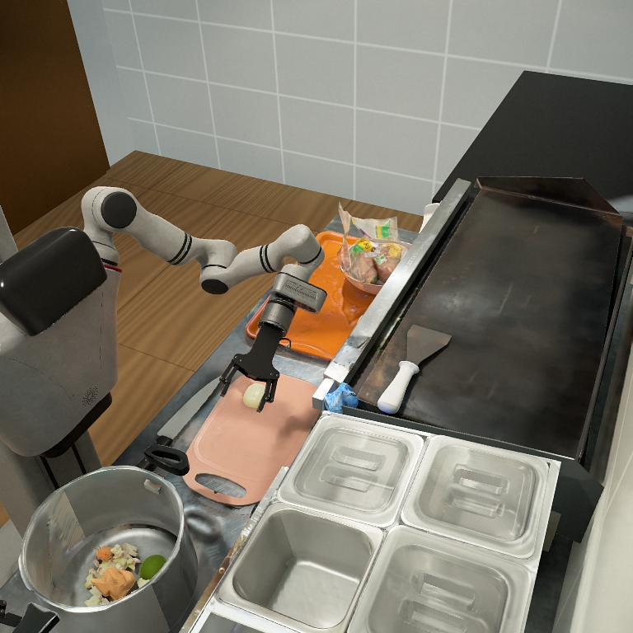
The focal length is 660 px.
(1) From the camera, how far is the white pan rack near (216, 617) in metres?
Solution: 0.86
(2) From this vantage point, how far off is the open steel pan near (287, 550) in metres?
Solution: 0.95
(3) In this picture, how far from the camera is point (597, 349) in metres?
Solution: 1.20
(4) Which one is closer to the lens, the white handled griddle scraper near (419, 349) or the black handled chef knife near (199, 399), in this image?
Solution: white handled griddle scraper
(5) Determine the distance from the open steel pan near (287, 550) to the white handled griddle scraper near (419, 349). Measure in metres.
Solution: 0.44
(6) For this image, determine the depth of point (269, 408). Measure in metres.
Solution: 1.42
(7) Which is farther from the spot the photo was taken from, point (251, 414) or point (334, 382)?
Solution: point (251, 414)
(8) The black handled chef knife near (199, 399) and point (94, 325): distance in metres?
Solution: 0.35
